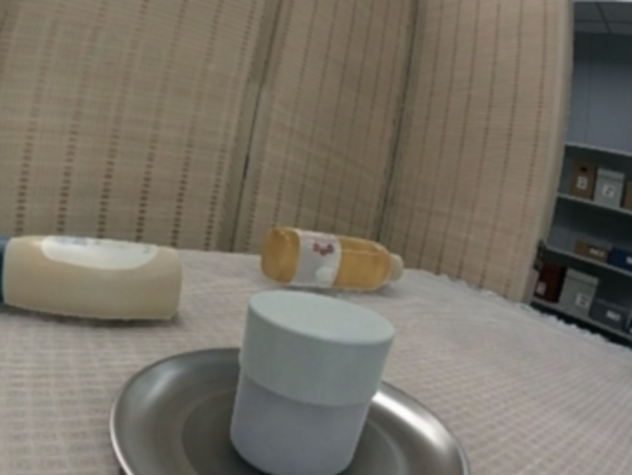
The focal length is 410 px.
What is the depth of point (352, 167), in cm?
91.0
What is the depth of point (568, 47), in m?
0.53
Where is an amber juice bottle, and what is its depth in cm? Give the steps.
Position in the image: (298, 252)
Edges: (324, 287), (329, 234)
Size in the image = √((329 − 324)² + (287 − 234)²) = 53 px
True size ≈ 5.8 cm
Distance from the camera = focal length × true size / size in the image = 410 × 5.8 / 53 = 44.9 cm
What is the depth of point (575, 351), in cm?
38.4
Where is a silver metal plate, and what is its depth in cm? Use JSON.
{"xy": [151, 411], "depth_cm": 15.1}
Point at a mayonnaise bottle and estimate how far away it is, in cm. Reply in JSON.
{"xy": [71, 267], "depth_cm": 21.7}
